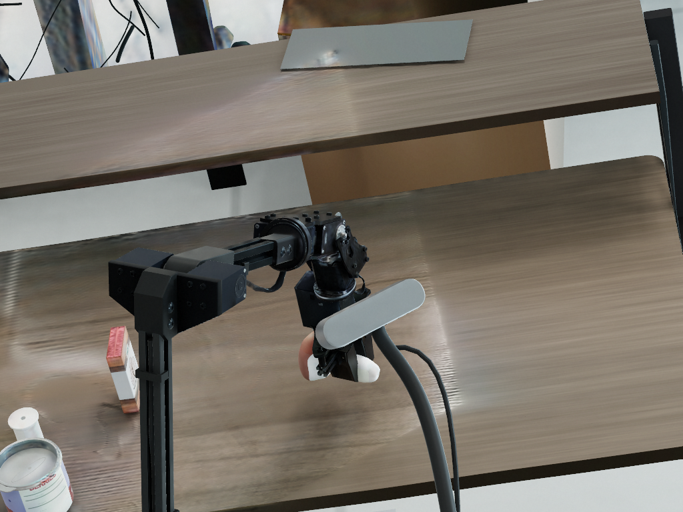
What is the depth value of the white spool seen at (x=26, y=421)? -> Estimated at 2.23 meters.
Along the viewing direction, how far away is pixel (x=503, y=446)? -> Close to 2.15 meters.
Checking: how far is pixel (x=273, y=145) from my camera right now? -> The depth is 2.36 meters.
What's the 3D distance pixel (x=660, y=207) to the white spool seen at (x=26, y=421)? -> Roughly 0.69 meters.
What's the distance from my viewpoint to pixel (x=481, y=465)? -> Somewhere near 2.14 meters.
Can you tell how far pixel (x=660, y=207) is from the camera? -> 2.39 meters from the camera.
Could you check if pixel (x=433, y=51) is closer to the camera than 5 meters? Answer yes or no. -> yes
